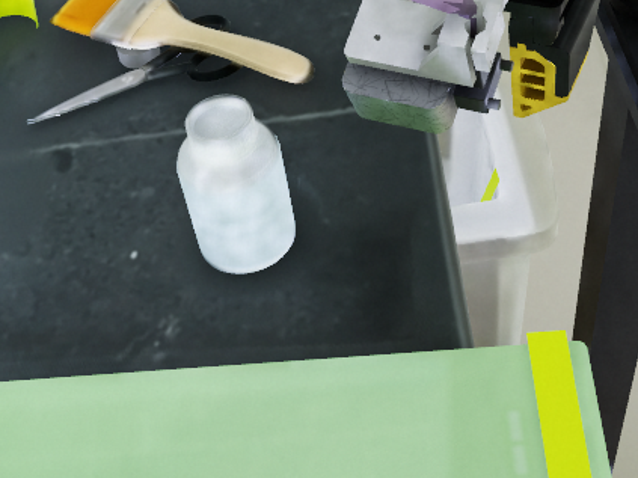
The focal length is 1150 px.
Distance, the white bottle located at column 230, row 178 to point column 263, row 385? Tell me briefly.
Best guess: 3.9 in.

Would point column 518, row 436 be more than 15 in from the camera in this shot?
yes

How far off is the wooden paint brush located at column 151, row 29 from whoever took this picture? Tell me briefly.
The camera is 26.4 in from the wooden paint brush located at column 151, row 29.

What's the distance from my viewpoint to the yellow tape strip located at column 561, row 410? Tell me briefly.
I'd estimate 20.5 in.

Looking at this photo, is the scissors located at column 92, row 97 farther from the camera than the white bottle located at column 230, row 178?
yes

Q: distance between the yellow tape strip located at column 561, row 410 and the wooden paint brush located at column 151, row 29? Tell me briefly.
About 12.8 in, straight-line.

Is point column 263, row 385 nearer the camera than point column 498, row 175, or is it the reverse? Tell me briefly.
The nearer one is point column 263, row 385.

Work out how far point column 614, row 67 is from the camera's viewpoint. Tell me briefly.
About 25.2 in.

